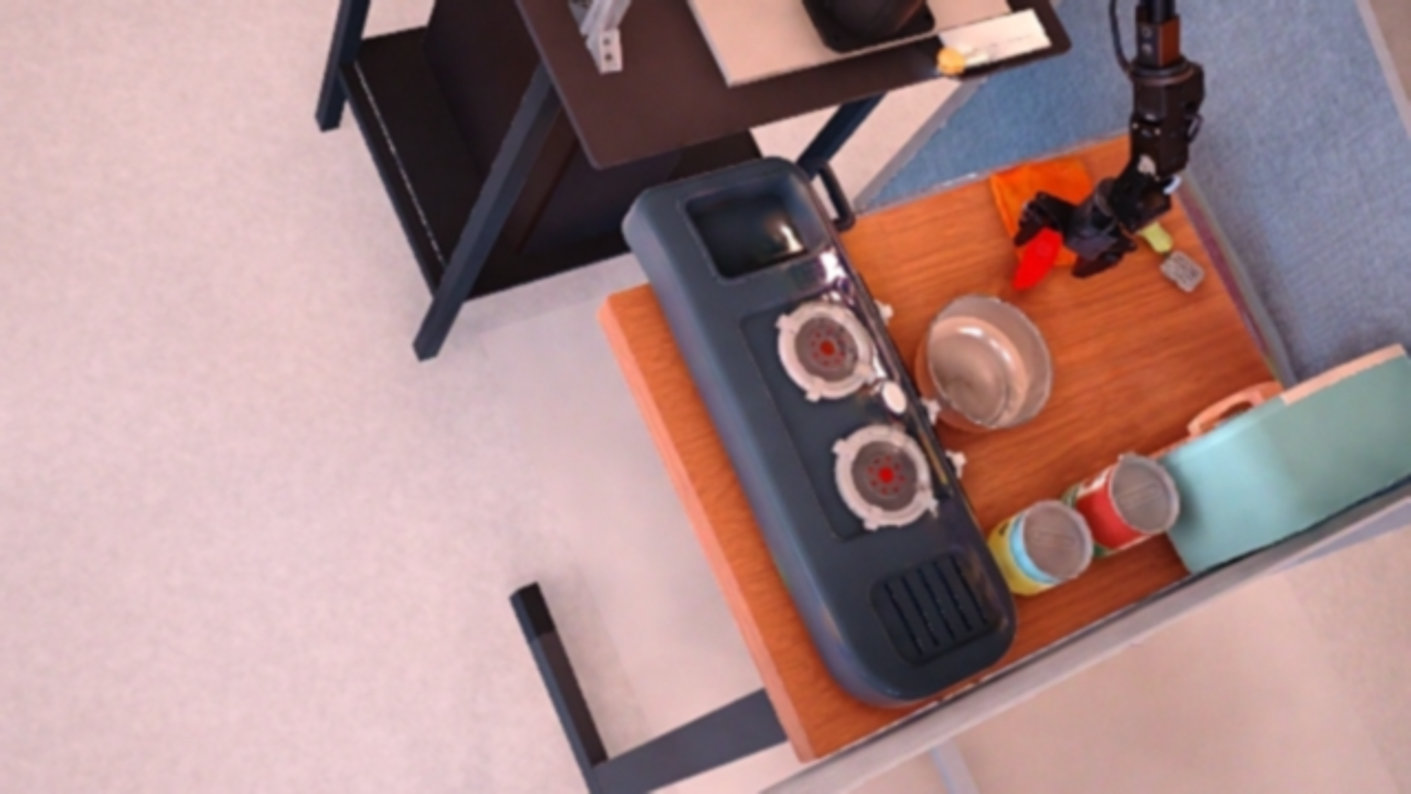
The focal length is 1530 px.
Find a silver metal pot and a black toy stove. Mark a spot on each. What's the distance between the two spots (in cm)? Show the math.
Silver metal pot: pixel (982, 336), depth: about 133.0 cm
Black toy stove: pixel (772, 256), depth: about 127.5 cm
Gap in the image plane: about 19.5 cm
Depth gap = 133.0 - 127.5 = 5.5 cm
Distance = sqrt(gap in the image plane^2 + depth gap^2) = sqrt(19.5^2 + 5.5^2) = 20.3 cm
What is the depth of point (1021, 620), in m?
1.25
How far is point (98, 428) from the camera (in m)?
1.76
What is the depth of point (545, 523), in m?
1.91
